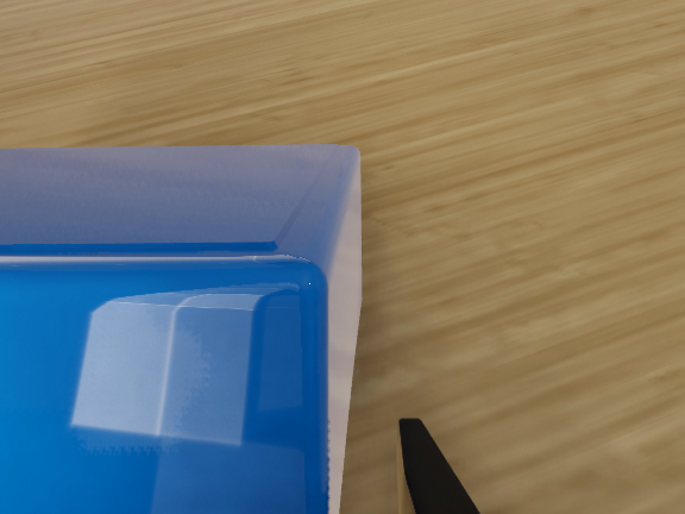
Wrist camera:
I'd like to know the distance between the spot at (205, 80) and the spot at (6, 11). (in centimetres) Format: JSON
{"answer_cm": 11.1}
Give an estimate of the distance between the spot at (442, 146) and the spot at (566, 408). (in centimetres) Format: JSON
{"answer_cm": 9.9}
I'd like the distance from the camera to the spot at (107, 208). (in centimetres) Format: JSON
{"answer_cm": 7.7}
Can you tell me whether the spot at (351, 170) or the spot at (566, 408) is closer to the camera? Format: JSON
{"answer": "spot at (351, 170)"}
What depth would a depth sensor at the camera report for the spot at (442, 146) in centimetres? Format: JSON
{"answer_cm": 20.5}
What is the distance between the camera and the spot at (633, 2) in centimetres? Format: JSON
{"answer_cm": 25.5}
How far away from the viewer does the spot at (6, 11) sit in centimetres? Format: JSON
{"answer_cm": 26.7}
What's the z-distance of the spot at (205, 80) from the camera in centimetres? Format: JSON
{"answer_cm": 23.2}
